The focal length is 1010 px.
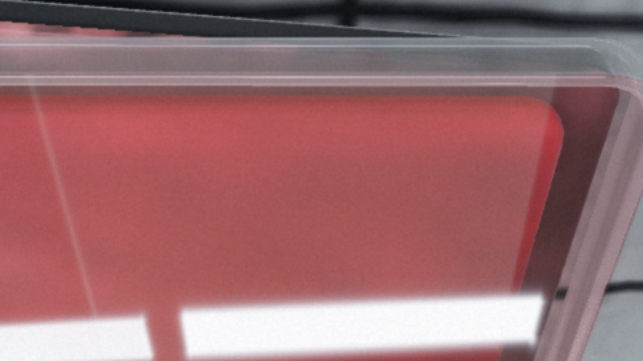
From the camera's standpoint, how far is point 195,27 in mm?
82

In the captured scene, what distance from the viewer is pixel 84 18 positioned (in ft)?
0.265

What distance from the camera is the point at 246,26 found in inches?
3.27

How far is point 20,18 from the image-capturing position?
80 millimetres

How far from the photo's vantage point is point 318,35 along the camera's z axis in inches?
3.29

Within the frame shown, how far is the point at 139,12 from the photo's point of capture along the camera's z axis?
3.25 inches

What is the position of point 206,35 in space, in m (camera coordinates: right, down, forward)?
(-0.009, -0.012, 0.081)

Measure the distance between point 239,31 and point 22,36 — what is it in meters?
0.018

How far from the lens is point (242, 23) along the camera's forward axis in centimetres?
8.3

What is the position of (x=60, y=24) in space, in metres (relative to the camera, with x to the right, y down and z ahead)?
(-0.021, -0.013, 0.080)

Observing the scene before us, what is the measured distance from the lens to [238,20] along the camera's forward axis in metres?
0.083

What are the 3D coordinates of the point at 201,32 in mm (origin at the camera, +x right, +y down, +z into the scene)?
(-10, -12, 82)

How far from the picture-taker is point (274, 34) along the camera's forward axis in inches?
3.26

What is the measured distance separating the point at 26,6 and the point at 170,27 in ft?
0.039
